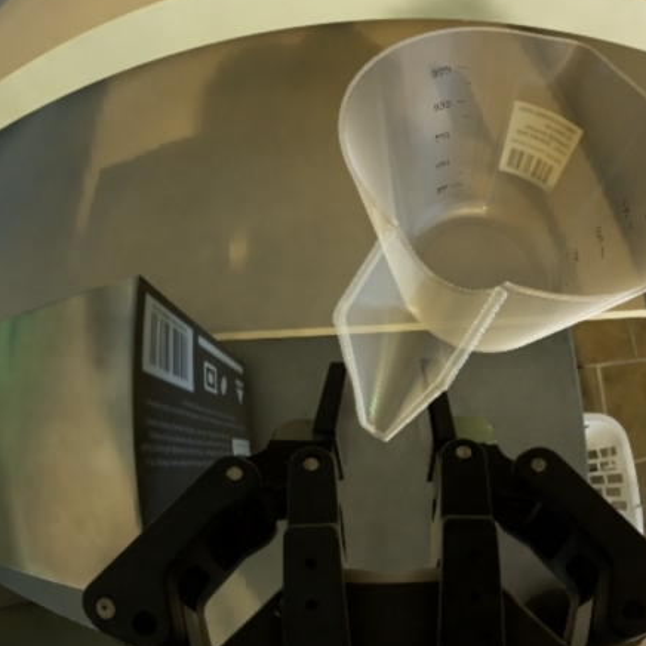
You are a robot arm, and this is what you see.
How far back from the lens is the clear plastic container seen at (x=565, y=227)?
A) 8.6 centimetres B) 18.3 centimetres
B) 18.3 centimetres
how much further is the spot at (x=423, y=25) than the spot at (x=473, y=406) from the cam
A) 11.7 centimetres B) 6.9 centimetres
A) 11.7 centimetres
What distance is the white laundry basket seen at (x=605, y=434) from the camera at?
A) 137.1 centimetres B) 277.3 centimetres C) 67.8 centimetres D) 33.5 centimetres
C) 67.8 centimetres
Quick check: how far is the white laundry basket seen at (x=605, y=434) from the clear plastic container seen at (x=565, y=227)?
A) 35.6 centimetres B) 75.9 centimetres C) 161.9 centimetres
B) 75.9 centimetres
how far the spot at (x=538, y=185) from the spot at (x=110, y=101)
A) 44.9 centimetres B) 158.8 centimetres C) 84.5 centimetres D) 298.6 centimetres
A) 44.9 centimetres
